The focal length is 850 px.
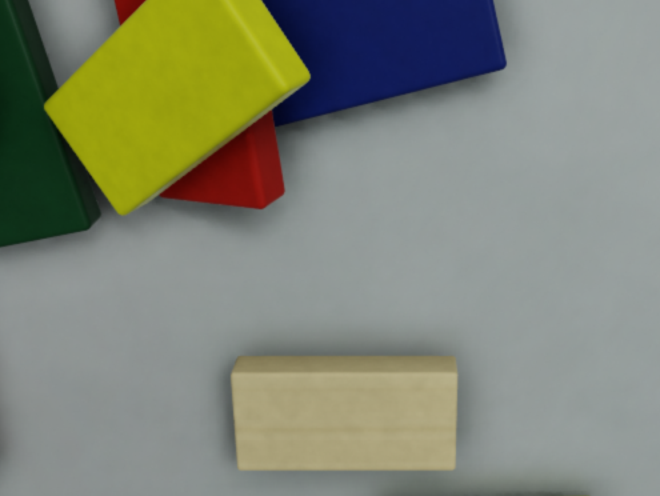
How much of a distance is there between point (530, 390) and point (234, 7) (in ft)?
0.295

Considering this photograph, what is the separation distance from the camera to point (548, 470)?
163 millimetres

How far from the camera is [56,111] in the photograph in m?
0.133

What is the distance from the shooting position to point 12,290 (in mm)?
157

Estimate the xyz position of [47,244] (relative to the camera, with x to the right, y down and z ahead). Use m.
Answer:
(-0.049, -0.001, 0.153)

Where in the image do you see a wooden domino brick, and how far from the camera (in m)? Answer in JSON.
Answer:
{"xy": [355, 392], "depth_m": 0.150}

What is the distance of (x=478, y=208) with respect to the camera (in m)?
0.144

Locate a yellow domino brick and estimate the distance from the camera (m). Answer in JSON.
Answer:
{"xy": [178, 78], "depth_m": 0.117}

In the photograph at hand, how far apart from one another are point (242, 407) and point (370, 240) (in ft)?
0.122

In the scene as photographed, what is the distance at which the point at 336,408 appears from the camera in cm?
15.2

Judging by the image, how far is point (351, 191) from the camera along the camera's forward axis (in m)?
0.144

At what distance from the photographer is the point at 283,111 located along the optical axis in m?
0.132

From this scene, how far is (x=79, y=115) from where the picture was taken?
0.429ft

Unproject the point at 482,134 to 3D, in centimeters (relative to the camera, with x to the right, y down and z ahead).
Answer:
(2.5, -1.9, 13.9)

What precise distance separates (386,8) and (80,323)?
0.261 ft

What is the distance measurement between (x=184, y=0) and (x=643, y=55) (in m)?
0.073
